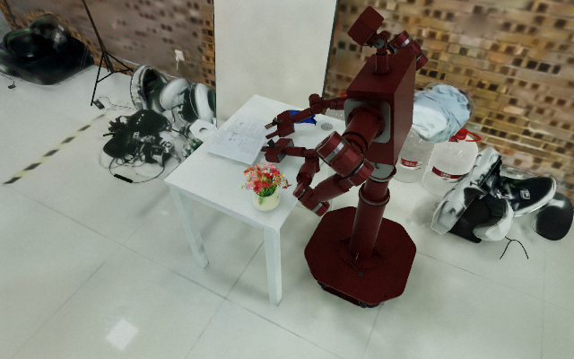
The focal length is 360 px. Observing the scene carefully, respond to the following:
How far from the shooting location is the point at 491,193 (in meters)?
2.41

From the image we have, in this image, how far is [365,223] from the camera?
69.31 inches

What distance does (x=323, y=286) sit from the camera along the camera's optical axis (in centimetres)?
203.1

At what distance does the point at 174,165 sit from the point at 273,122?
1320mm

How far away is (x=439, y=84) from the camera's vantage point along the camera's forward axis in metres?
2.35

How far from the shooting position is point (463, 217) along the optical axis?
7.590ft

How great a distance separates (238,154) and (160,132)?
5.409ft

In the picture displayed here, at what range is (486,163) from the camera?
2333 millimetres

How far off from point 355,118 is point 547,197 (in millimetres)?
1860

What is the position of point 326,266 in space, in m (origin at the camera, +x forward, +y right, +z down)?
(1.960, 0.211, 0.468)

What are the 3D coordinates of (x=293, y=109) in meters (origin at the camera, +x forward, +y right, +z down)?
(2.005, 0.037, -0.385)

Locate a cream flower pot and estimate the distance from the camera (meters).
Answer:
[264, 199], 1.510 meters

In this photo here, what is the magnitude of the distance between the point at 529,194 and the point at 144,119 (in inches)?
118.25

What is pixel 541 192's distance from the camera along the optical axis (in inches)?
93.23

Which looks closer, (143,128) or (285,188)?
(285,188)

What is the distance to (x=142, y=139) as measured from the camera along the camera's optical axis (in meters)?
2.95

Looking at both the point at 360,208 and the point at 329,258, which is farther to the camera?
the point at 329,258

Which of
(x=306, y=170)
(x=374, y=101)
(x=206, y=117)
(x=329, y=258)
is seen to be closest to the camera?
(x=374, y=101)
